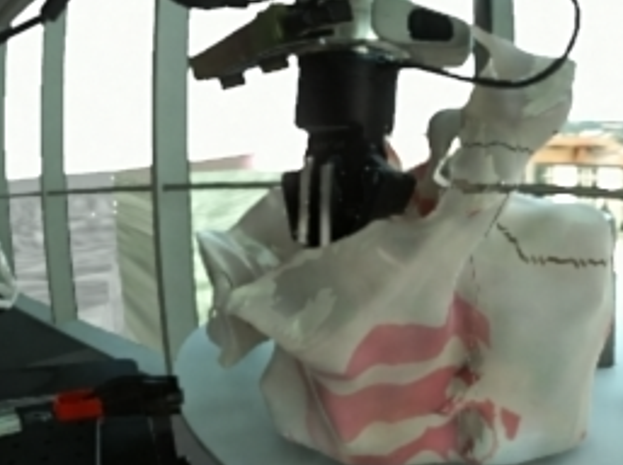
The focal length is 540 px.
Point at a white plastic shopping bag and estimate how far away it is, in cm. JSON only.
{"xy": [391, 296], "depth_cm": 28.4}
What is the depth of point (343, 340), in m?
0.291
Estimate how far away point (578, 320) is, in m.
0.305
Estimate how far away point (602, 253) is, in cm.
31.1
